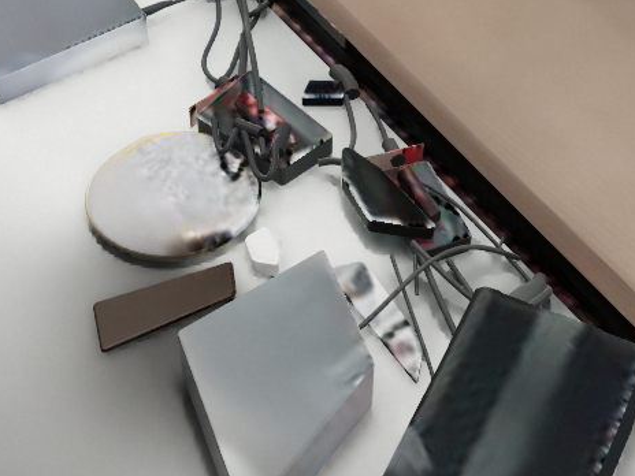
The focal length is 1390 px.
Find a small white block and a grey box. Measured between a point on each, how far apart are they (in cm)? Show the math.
Small white block: at (263, 259), depth: about 101.7 cm
Grey box: at (253, 385), depth: about 90.5 cm
Difference in the image plane: about 8.7 cm
Depth difference = 101.7 - 90.5 = 11.2 cm
Straight-line distance = sqrt(difference in the image plane^2 + depth difference^2) = sqrt(8.7^2 + 11.2^2) = 14.2 cm
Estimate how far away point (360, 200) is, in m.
1.02
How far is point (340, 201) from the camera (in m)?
1.07
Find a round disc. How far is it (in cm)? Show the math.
Location: (171, 194)
Opposite edges: (85, 196), (261, 196)
Size in pixels = 261 - 85 = 176 px
Real size: about 13.5 cm
Depth = focal length * real size / size in pixels = 1390 * 13.5 / 176 = 106.6 cm
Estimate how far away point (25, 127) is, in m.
1.14
